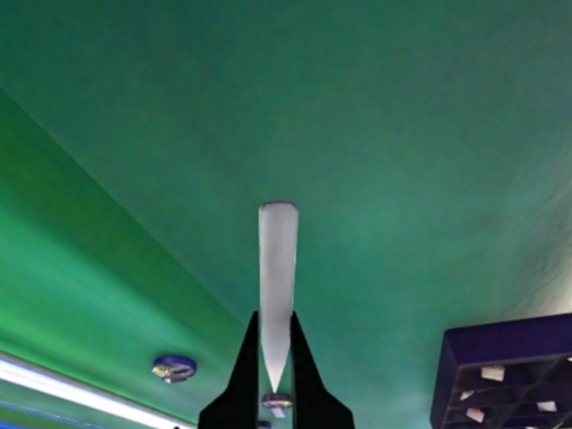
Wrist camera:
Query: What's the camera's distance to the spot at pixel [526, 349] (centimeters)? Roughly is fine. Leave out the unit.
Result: 23
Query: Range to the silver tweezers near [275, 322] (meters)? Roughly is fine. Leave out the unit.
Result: 0.10
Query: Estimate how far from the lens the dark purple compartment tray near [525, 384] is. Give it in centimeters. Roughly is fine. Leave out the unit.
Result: 27
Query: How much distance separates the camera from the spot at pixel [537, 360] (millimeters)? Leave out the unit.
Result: 233
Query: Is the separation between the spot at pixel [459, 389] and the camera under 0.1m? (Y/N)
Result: N
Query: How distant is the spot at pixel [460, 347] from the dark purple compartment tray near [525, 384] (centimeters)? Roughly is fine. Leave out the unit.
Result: 9
